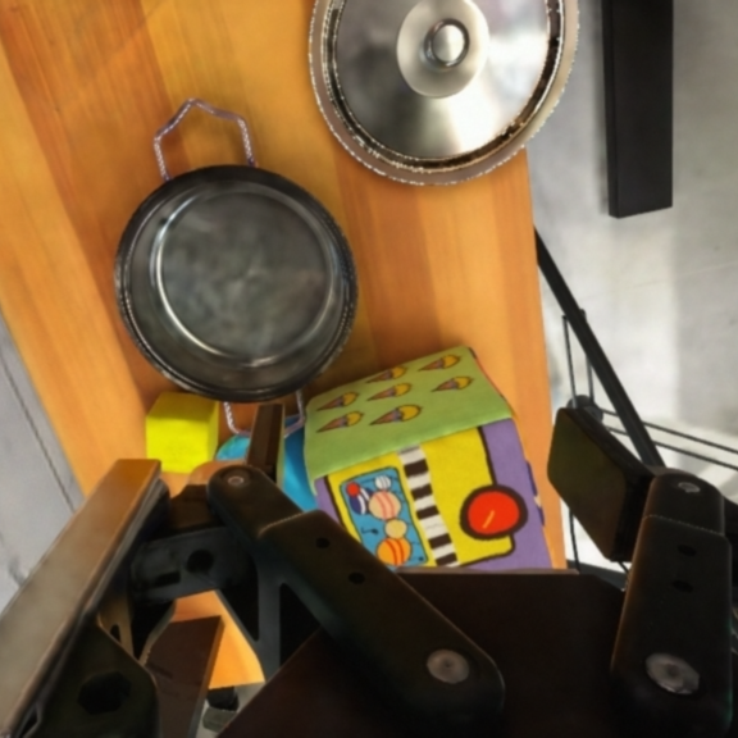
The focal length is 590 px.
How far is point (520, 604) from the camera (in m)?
0.086
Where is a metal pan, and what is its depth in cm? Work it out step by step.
Pixel: (204, 241)
Edge pixels: (150, 193), (326, 370)
Span in pixels = sqrt((326 - 150)^2 + (370 - 193)^2) = 250 px
Actual span ≈ 10.1 cm
Distance = focal length * actual span / span in pixels = 590 * 10.1 / 250 = 23.8 cm
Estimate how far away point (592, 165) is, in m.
0.774
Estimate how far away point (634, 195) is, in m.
0.749
